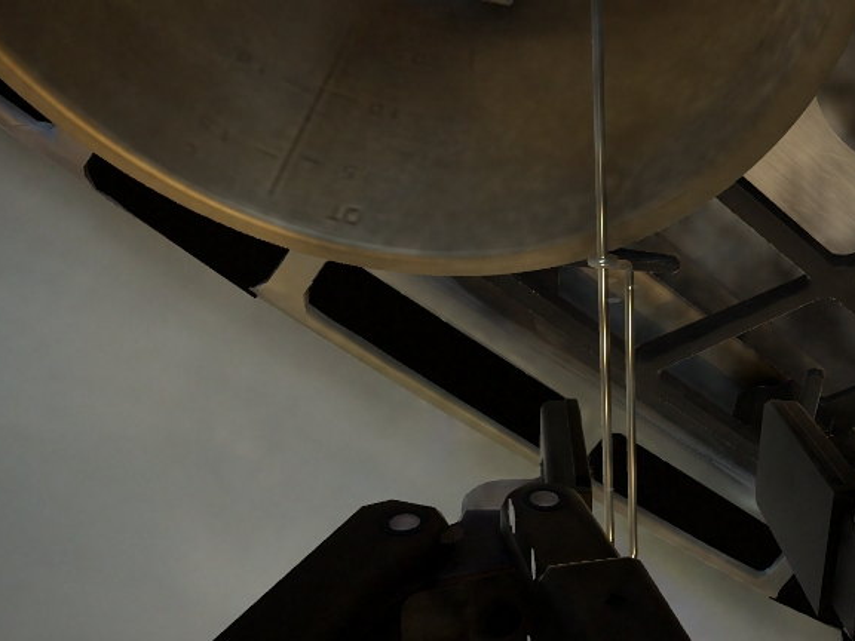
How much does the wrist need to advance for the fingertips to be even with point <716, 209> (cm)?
26.2 cm
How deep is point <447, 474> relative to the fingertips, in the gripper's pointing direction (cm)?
23.8 cm
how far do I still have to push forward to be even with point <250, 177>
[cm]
5.6 cm
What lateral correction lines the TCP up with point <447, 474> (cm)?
left by 6.1 cm
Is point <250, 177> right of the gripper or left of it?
left
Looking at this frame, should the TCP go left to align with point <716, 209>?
no
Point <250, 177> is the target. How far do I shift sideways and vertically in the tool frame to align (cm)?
left by 8.9 cm; up by 4.4 cm
